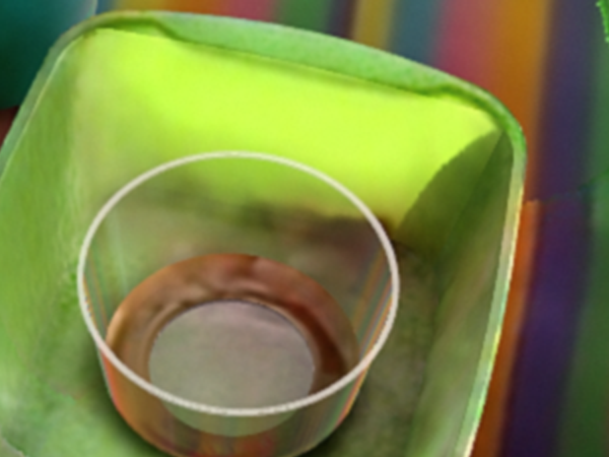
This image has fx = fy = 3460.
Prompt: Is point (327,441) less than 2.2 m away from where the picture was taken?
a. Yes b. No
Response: a. Yes

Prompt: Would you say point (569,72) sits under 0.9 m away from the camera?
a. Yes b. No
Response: b. No

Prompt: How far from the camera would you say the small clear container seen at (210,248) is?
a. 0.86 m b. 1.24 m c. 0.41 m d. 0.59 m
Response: b. 1.24 m

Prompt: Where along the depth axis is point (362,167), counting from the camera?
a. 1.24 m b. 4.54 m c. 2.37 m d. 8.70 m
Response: a. 1.24 m

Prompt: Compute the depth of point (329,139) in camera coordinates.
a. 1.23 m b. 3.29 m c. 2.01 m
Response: a. 1.23 m

